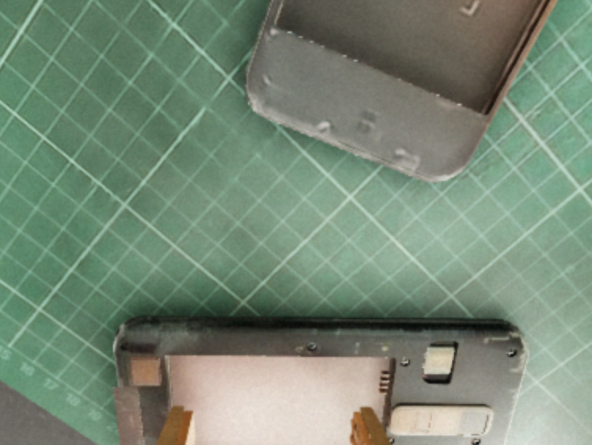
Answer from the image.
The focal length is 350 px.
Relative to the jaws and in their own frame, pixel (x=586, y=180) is 9.6 cm to the right, 8.0 cm up and 1.3 cm forward.
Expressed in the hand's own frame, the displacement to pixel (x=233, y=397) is 1.3 cm to the left, 0.2 cm up and 1.0 cm forward.
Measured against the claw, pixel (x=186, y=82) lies left.
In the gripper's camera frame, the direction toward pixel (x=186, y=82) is up.
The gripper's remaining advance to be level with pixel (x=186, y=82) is 1.5 cm.
